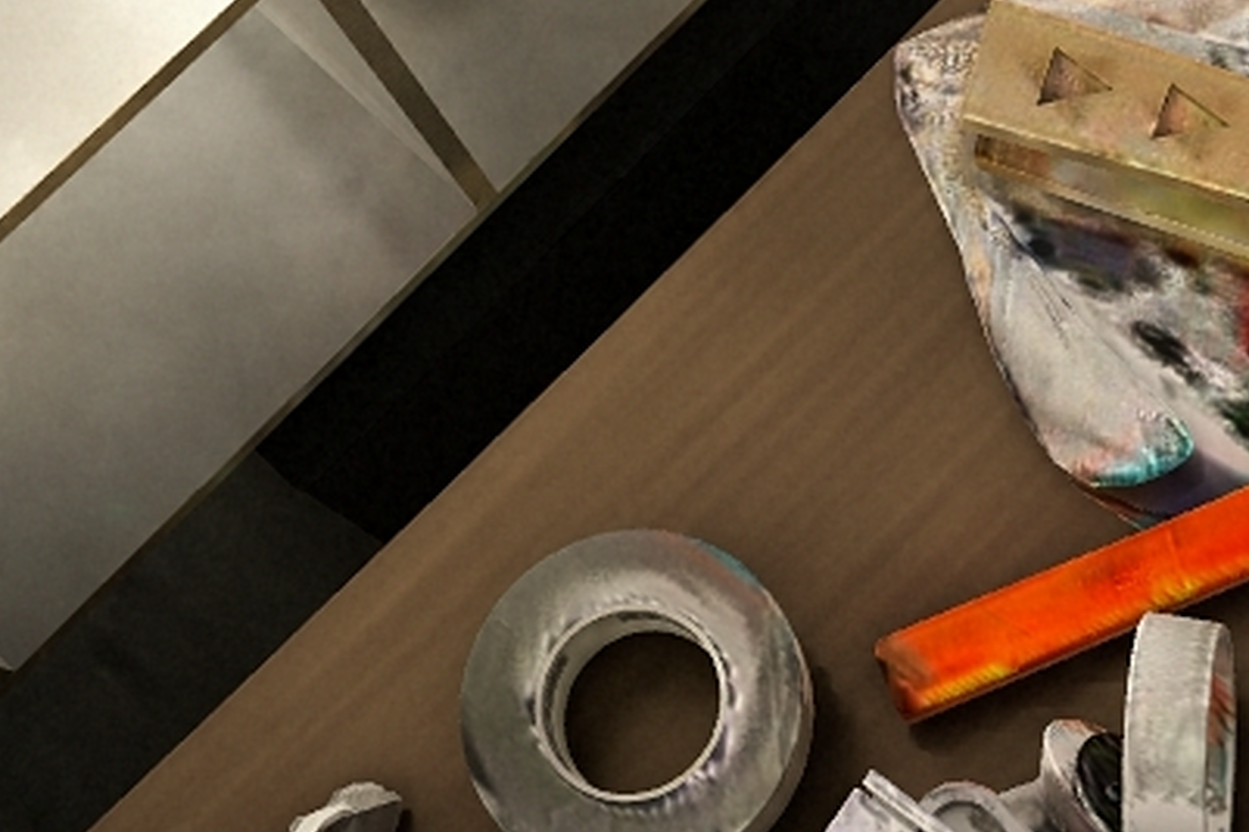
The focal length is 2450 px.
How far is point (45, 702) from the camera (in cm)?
156.9
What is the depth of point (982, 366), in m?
0.88
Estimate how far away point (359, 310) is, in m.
1.13
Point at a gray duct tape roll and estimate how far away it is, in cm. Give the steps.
Pixel: (646, 568)
Edge pixels: (461, 696), (812, 696)
Apparent span = 812 - 461 = 351 px
Real span ≈ 11.6 cm
Distance = focal length * real span / apparent span = 2450 * 11.6 / 351 = 81.0 cm
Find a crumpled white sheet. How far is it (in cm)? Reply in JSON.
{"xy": [1154, 353], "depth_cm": 88.1}
